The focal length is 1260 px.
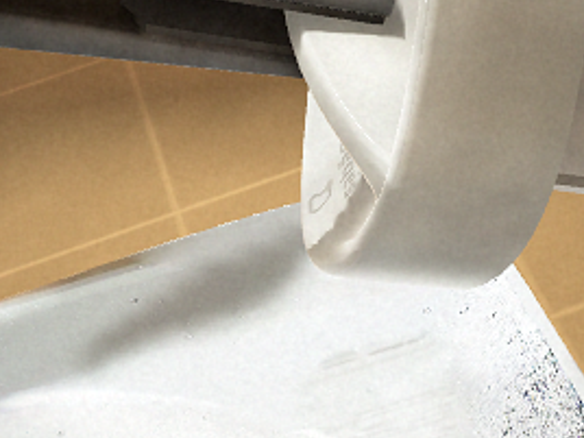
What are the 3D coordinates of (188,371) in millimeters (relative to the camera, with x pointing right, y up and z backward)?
(-47, -70, -578)

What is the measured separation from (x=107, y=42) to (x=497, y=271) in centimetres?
9.4

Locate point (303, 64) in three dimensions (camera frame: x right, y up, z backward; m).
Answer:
(0.003, 0.031, -0.256)

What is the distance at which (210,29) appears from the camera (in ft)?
0.877

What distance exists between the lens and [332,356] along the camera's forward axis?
565 millimetres

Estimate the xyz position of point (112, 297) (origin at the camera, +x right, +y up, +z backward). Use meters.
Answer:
(-0.090, -0.039, -0.633)

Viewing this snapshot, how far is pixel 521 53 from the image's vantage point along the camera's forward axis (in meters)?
0.223

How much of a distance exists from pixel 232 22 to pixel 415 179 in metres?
0.066

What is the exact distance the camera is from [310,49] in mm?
255

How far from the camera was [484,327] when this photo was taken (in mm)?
532

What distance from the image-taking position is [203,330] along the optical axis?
1.956 ft

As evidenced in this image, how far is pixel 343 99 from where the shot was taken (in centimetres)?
24.3

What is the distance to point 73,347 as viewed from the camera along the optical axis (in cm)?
61.0

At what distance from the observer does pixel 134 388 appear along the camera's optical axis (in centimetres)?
57.9

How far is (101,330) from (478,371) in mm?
193

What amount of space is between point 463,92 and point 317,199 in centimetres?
9.9
